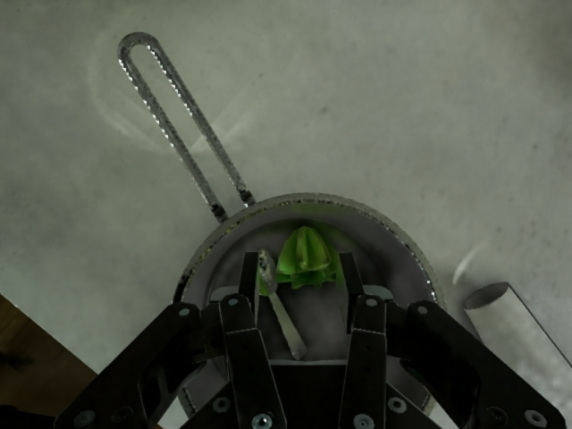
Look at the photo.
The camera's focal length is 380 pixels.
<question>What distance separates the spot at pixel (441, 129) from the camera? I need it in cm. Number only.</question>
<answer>36.6</answer>
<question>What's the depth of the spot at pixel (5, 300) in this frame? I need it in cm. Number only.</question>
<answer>117.2</answer>
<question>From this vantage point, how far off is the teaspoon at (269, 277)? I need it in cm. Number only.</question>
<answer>32.4</answer>
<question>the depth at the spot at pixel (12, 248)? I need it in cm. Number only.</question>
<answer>32.4</answer>
